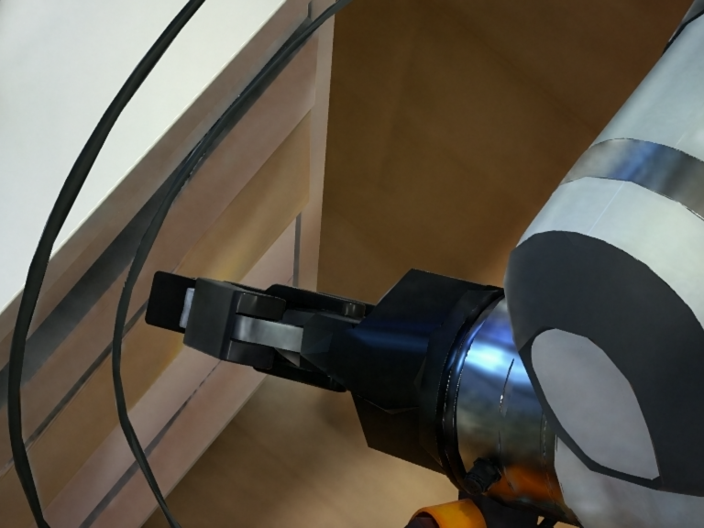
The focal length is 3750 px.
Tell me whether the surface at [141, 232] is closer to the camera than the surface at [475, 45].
yep
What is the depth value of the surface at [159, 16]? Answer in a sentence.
Along the camera's viewing axis, the surface at [159, 16] is 1.44 metres out.
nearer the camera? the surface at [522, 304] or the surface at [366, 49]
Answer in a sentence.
Of the surface at [522, 304] and the surface at [366, 49], the lower depth value goes to the surface at [522, 304].
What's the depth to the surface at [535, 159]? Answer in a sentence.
The surface at [535, 159] lies at roughly 2.21 metres from the camera.
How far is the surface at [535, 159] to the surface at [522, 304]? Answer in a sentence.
Taking depth into account, the surface at [535, 159] and the surface at [522, 304] are 0.96 metres apart.
